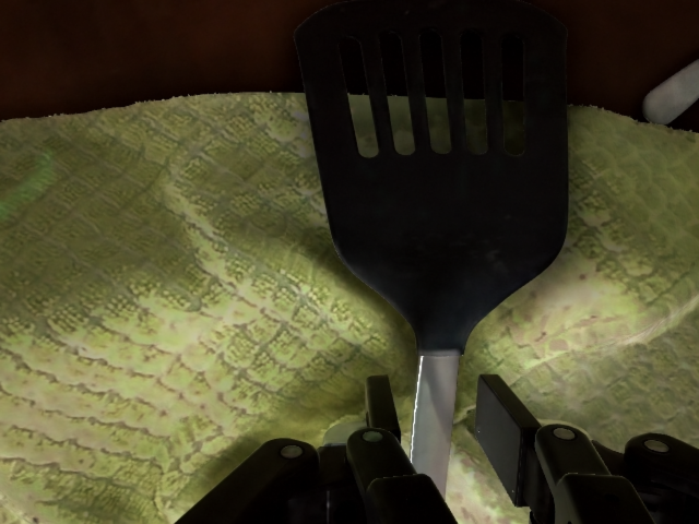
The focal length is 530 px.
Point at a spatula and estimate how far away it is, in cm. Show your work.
Pixel: (387, 225)
Edges: (336, 250), (562, 248)
Apparent size = √((562 − 336)² + (250 − 248)²) = 226 px
Real size ≈ 6.1 cm
Distance from the camera = focal length × real size / apparent size = 530 × 6.1 / 226 = 14.3 cm
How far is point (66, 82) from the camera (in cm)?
18.4
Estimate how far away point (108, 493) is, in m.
0.177
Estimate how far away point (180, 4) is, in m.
0.180
